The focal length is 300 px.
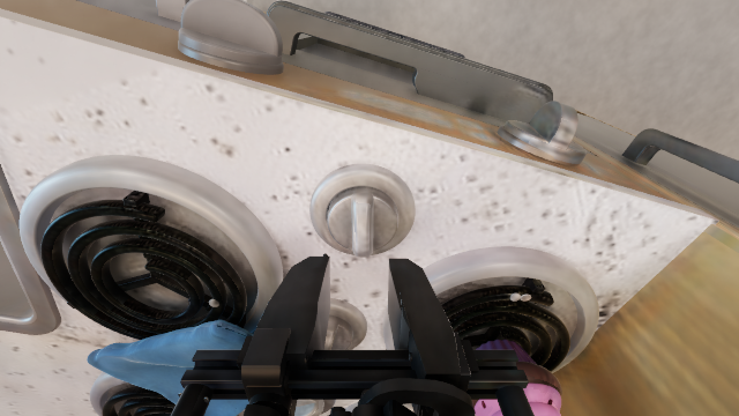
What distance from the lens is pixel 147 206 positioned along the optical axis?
0.139 m

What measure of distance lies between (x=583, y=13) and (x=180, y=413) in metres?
0.856

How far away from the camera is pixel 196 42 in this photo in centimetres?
14.7

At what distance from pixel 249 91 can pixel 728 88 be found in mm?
1064

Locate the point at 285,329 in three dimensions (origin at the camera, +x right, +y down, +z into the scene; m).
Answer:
(-0.025, 0.036, 0.089)

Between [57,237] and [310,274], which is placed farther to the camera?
[57,237]

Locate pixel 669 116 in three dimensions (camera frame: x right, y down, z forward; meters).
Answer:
(0.721, -0.221, 0.724)

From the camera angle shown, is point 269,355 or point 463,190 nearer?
point 269,355

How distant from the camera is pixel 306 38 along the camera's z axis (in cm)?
38.3

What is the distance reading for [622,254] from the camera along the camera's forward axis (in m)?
0.171

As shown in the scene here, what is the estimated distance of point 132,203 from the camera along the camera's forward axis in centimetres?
13.6

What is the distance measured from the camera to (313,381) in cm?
8.5

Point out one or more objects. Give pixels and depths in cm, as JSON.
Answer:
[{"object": "stove knob", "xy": [367, 222], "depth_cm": 13.7}, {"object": "panel knob", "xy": [547, 126], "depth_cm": 18.4}]

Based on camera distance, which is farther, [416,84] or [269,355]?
[416,84]

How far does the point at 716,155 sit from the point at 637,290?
0.388 ft

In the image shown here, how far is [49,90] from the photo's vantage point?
0.127 metres

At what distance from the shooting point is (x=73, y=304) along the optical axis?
16.9cm

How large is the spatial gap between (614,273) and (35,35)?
0.987 feet
